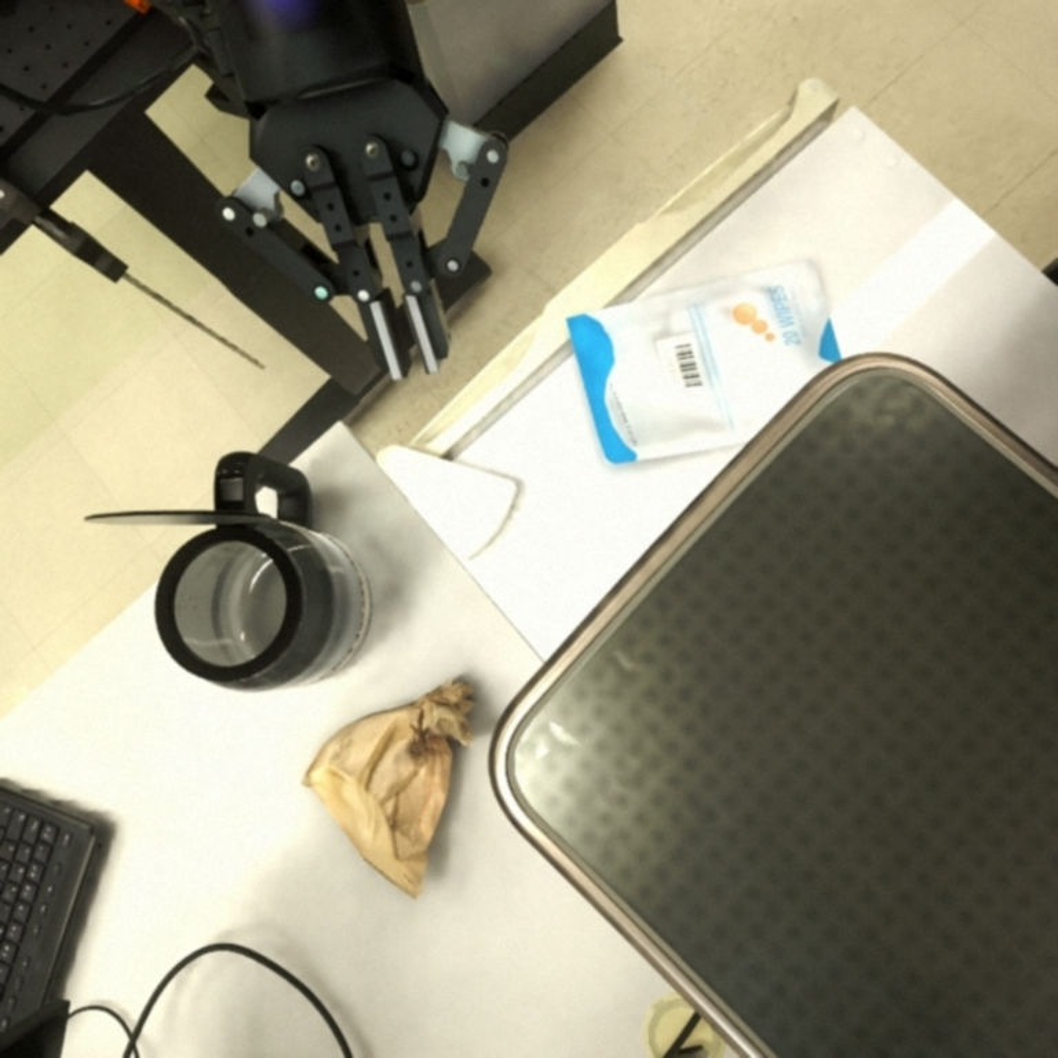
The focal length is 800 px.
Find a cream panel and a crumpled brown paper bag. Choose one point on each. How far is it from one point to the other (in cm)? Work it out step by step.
Cream panel: at (517, 358), depth ≈ 67.9 cm
Crumpled brown paper bag: at (401, 768), depth ≈ 69.1 cm
Offset across the image ≈ 36.7 cm
Depth offset = 69.1 - 67.9 = 1.2 cm
Total distance = sqrt(offset across the image^2 + depth offset^2) = sqrt(36.7^2 + 1.2^2) = 36.7 cm
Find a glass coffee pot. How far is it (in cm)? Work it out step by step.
Location: (295, 616)
Edges: (157, 630), (314, 530)
Apparent span = sqrt((314 - 157)^2 + (630 - 530)^2) = 186 px
Actual span ≈ 14.8 cm
Depth = focal length * actual span / apparent span = 800 * 14.8 / 186 = 63.7 cm
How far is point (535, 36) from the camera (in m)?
1.42
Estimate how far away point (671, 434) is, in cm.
61.9
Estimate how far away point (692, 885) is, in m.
0.24
